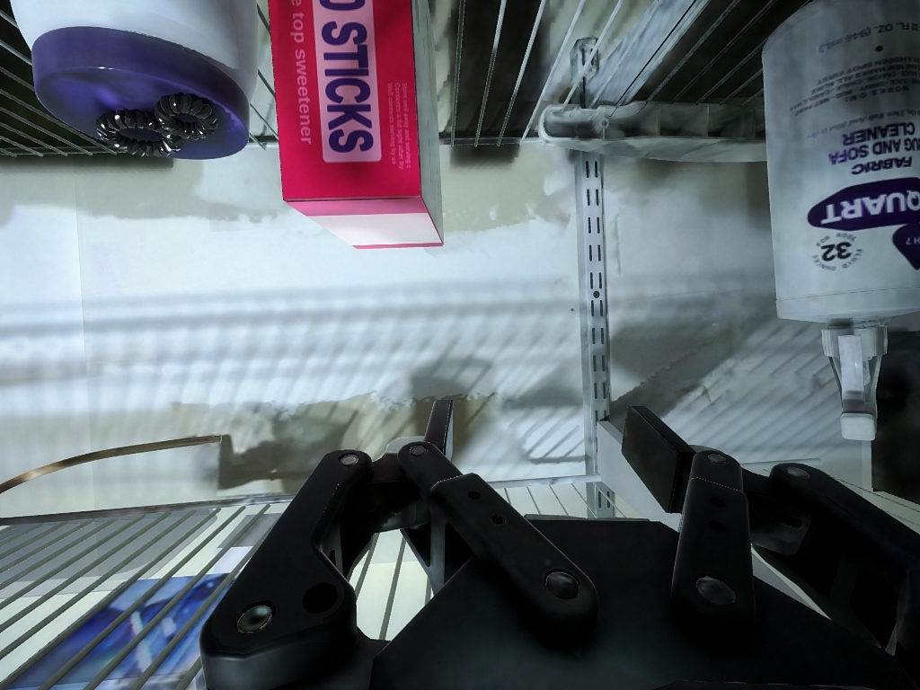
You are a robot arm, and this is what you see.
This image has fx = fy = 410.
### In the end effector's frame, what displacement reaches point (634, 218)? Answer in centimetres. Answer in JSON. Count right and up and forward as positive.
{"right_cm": 17, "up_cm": 9, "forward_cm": 36}

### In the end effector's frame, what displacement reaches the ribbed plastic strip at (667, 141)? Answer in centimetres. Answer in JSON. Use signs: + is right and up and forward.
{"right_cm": 16, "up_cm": 15, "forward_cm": 27}

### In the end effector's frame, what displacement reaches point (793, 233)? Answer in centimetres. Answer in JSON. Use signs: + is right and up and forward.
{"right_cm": 19, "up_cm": 7, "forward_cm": 14}

